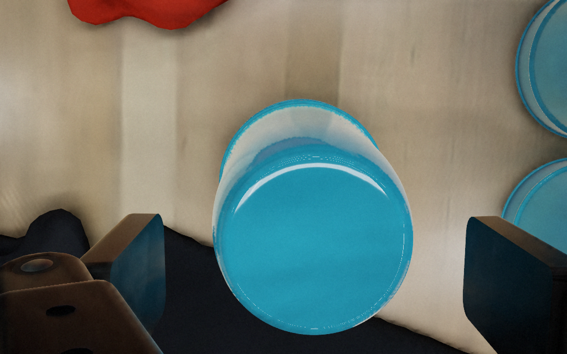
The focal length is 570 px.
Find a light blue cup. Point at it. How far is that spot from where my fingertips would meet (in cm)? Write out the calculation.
Where the fingertips would meet: at (312, 251), depth ≈ 12.9 cm
Light blue cup: at (314, 172), depth ≈ 14.5 cm
Forward = object depth - fingertip depth = 14.5 - 12.9 = 1.6 cm
Right of the fingertips ≈ 0.1 cm
Down from the fingertips ≈ -1.8 cm
Distance = √(forward² + right² + down²) = √(1.6² + 0.1² + (-1.8)²) = 2.4 cm
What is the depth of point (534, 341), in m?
0.090
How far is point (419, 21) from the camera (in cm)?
27.0
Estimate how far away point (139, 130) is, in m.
0.278
